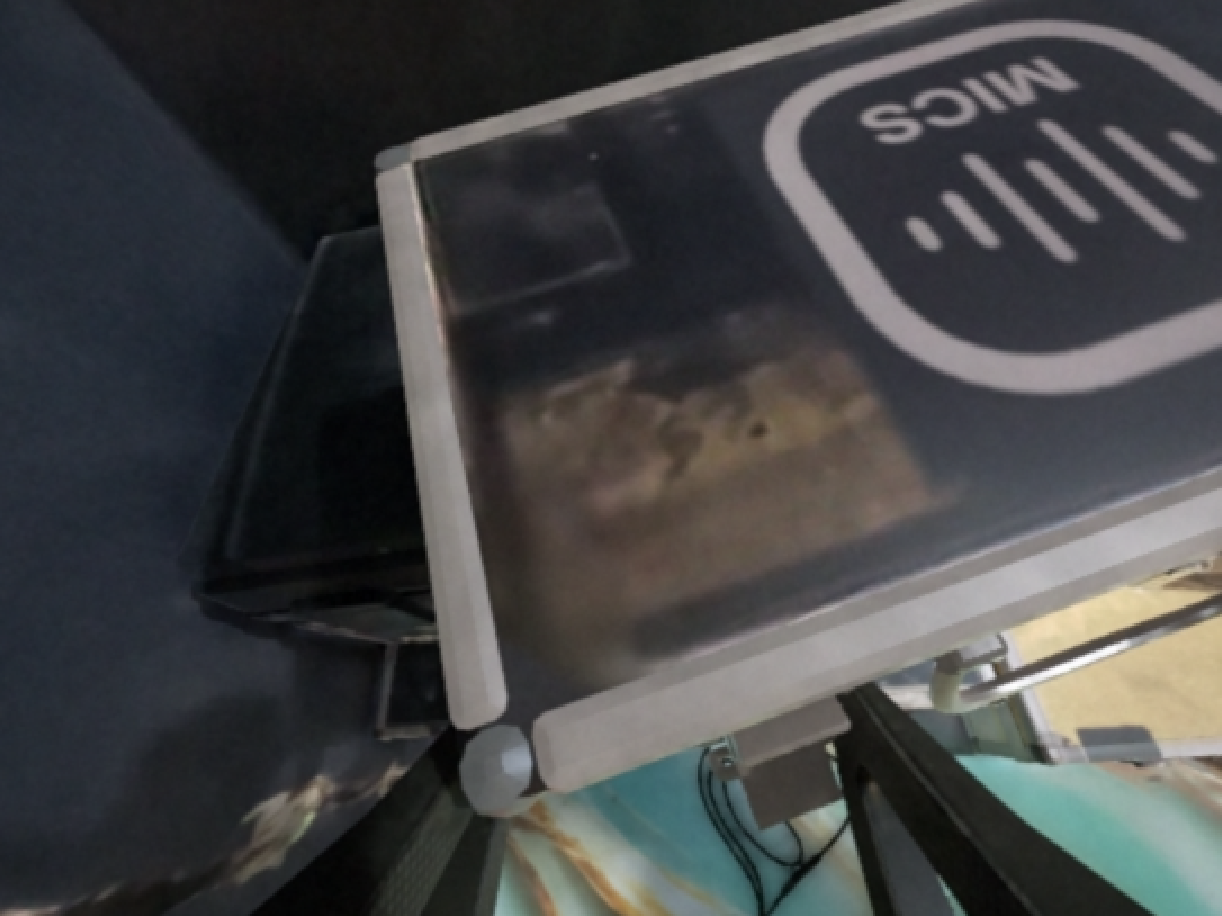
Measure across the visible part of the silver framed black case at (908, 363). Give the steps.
Actual size ≈ 17.9 cm
Edge pixels: (813, 27), (1003, 697)
Apparent size = sqrt((1003 - 813)^2 + (697 - 27)^2) = 696 px
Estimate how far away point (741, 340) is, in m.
0.08
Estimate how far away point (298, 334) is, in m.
0.26
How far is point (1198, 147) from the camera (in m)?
0.09
